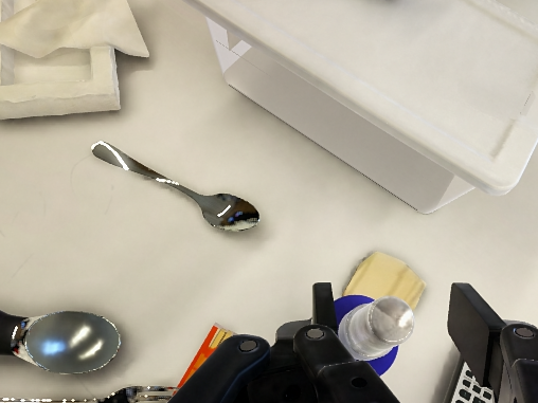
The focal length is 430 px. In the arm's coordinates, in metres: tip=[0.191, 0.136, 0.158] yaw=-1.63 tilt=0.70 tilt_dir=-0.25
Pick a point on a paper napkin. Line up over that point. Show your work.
Paper napkin: pixel (84, 16)
Going straight down, the gripper lands at: (348, 327)
Error right in the image ≈ -0.230 m
Error up in the image ≈ 0.326 m
Image right, in the arm's axes = (cos(yaw), sin(yaw)) = (cos(-1.63), sin(-1.63)) = (-0.059, -0.998)
Image up, in the arm's axes = (-sin(yaw), cos(yaw)) = (0.998, -0.059)
Move = error right × image right + error up × image up = -0.230 × (-0.059, -0.998) + 0.326 × (0.998, -0.059) = (0.339, 0.210) m
Goal = tip + move = (0.191, 0.136) + (0.339, 0.210) = (0.530, 0.346) m
Distance to move = √(0.339² + 0.210²) = 0.399 m
Already lined up (within 0.02 m)? 0.399 ≥ 0.02, so no
